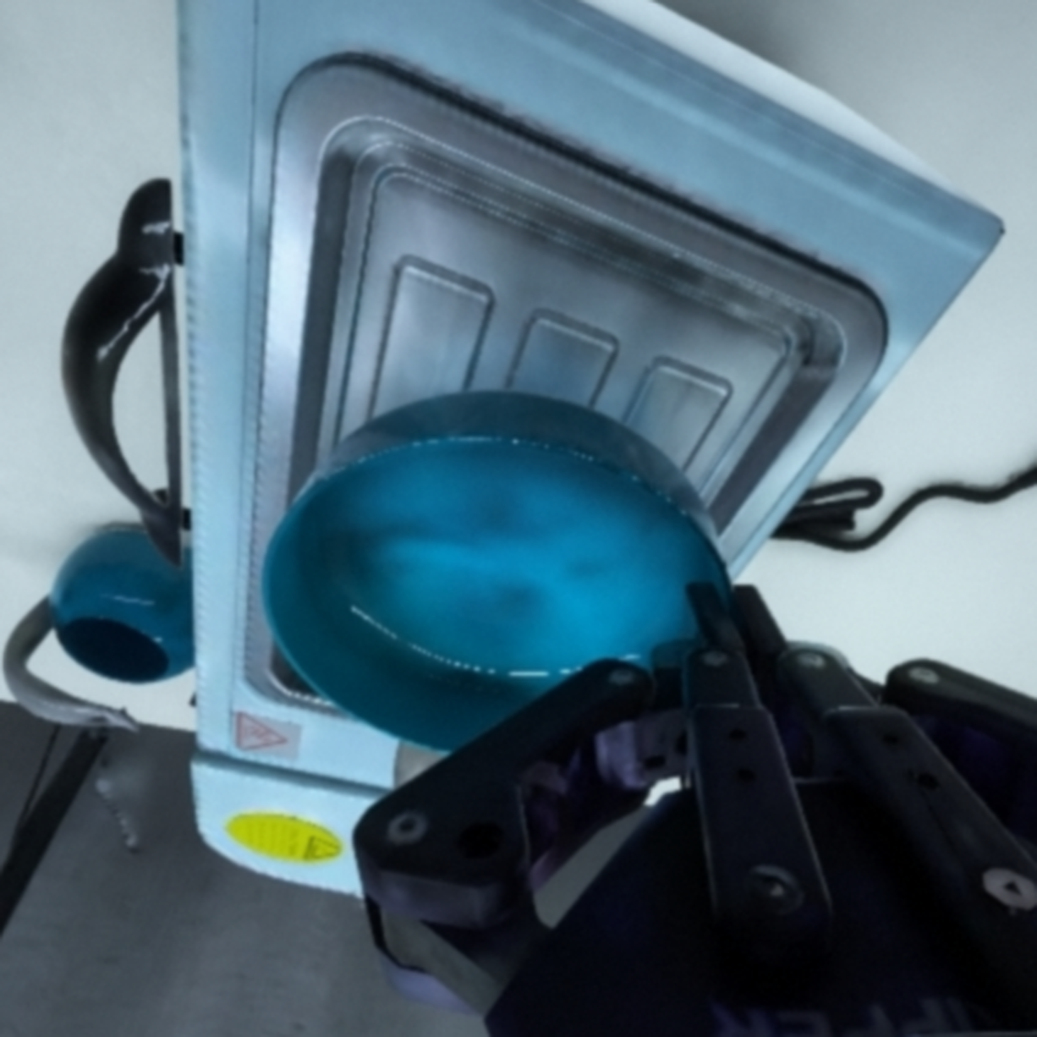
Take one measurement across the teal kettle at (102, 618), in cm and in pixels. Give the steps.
Actual size ≈ 13.7 cm
Opposite edges: (92, 725), (112, 528)
Size in pixels = √((112 − 92)² + (725 − 528)²) = 198 px
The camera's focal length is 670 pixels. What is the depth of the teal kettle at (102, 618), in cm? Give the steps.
Depth = focal length × actual size ÷ size in pixels = 670 × 13.7 ÷ 198 = 46.4 cm
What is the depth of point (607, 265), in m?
0.165
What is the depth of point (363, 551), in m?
0.179
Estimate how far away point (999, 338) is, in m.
0.372
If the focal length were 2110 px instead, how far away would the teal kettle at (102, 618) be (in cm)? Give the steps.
Depth = focal length × actual size ÷ size in pixels = 2110 × 13.7 ÷ 198 = 146.0 cm
